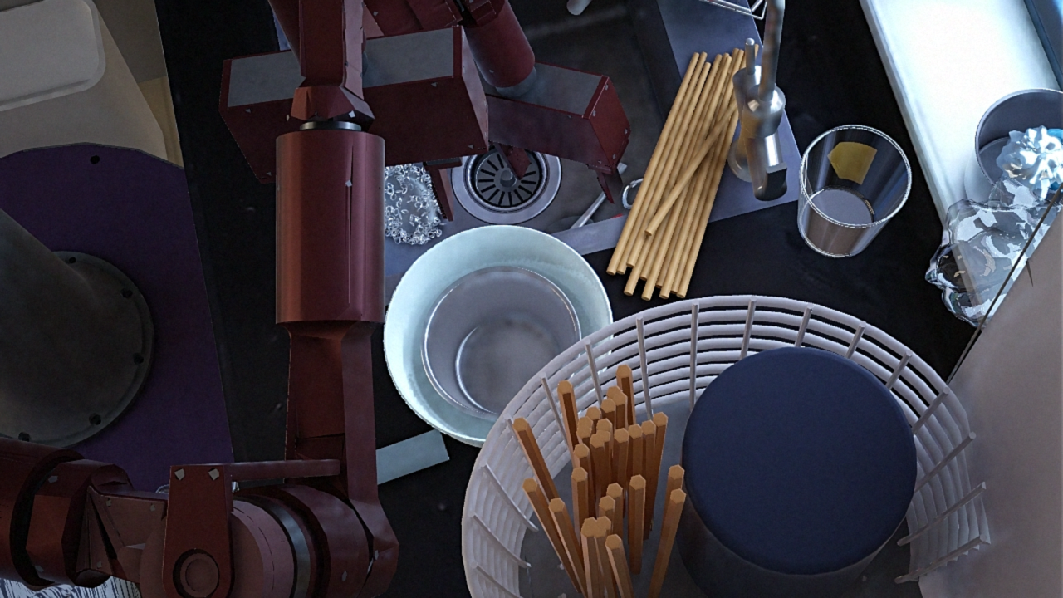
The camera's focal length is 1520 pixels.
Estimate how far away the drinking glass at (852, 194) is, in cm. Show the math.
Real span ≈ 8.6 cm
Endpoints: (804, 151), (886, 224)
Apparent span = √((886 − 804)² + (224 − 151)²) = 110 px
Depth = focal length × real span ÷ apparent span = 1520 × 8.6 ÷ 110 = 118.8 cm
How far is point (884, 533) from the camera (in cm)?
65.7
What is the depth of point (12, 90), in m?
2.147
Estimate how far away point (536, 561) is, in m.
0.819
